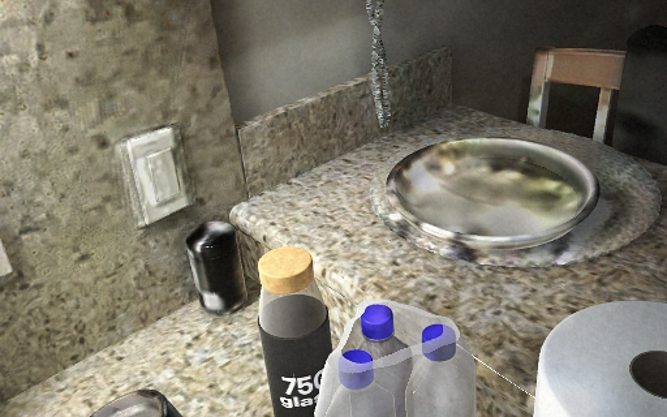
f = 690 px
- the shiny round dish at (549, 196) camera range: 0.91 meters
- point (368, 17) to the shiny round dish at (549, 196) straight line: 0.39 meters
- the bottle at (360, 356) camera distance: 0.60 meters
- depth at point (47, 312): 0.84 meters
- estimated 3D distance, the black cylindrical container at (227, 283) to point (51, 125): 0.30 meters
- point (308, 132) distance from the bottle at (360, 356): 0.49 meters
